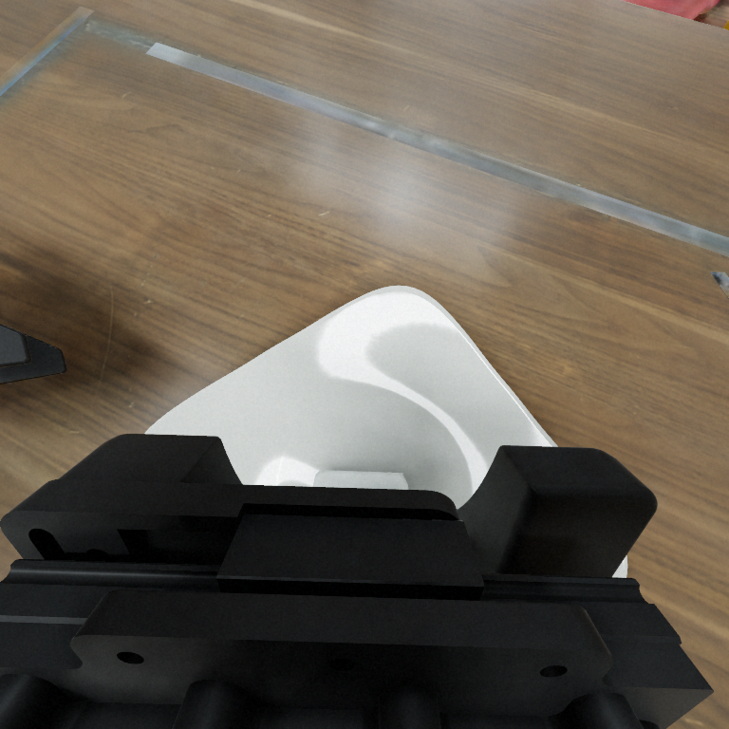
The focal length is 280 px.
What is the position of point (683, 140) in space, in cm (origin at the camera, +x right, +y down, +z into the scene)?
(27.5, -19.2, 24.5)

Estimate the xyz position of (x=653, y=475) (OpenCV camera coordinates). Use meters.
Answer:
(0.177, 0.068, 0.174)

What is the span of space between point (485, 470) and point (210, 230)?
0.845 feet

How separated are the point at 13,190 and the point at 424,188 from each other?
33.2 cm

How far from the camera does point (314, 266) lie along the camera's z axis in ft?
0.694

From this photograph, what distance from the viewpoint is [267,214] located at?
224 mm

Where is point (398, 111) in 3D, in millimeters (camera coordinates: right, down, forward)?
(30, -225, 253)

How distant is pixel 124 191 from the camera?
0.753ft

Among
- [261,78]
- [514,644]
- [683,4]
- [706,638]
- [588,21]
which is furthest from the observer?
[683,4]

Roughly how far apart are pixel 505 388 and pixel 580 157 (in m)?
0.225

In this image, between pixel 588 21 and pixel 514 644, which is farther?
pixel 588 21

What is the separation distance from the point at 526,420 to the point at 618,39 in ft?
1.318

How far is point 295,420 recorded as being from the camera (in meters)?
0.176

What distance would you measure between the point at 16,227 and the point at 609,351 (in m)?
0.449

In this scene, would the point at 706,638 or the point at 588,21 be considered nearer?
the point at 706,638

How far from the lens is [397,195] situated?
0.229 meters

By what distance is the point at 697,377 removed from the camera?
19.0cm

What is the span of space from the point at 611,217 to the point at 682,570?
241 mm

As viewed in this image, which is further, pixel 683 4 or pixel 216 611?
pixel 683 4

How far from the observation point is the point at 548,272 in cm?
21.1

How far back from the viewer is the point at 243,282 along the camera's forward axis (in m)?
0.208

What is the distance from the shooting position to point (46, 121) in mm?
249

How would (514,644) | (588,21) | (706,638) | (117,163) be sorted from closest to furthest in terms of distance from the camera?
1. (514,644)
2. (706,638)
3. (117,163)
4. (588,21)
